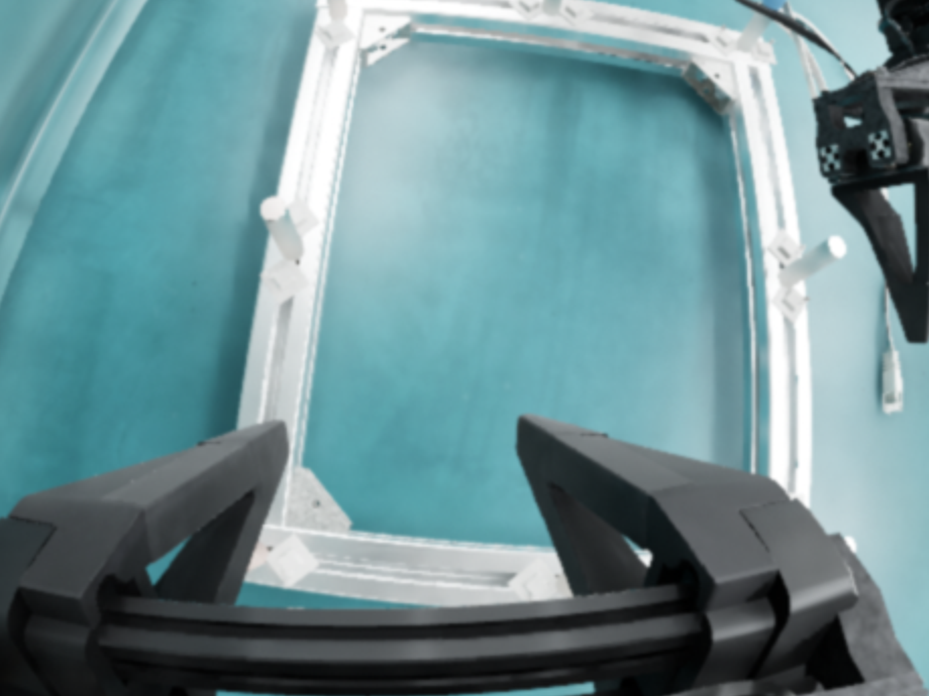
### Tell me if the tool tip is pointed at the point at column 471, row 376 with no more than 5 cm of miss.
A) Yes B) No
B

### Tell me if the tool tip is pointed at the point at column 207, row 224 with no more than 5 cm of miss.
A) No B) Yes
A

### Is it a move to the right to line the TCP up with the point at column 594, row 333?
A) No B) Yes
B

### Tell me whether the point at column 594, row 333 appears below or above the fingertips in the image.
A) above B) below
A

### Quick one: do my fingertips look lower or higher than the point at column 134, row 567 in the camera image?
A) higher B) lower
A

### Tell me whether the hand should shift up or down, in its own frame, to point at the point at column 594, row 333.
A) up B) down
B

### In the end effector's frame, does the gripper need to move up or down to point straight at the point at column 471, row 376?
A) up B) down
B

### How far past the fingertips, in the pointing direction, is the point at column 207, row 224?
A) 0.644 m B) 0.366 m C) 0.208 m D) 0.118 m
C

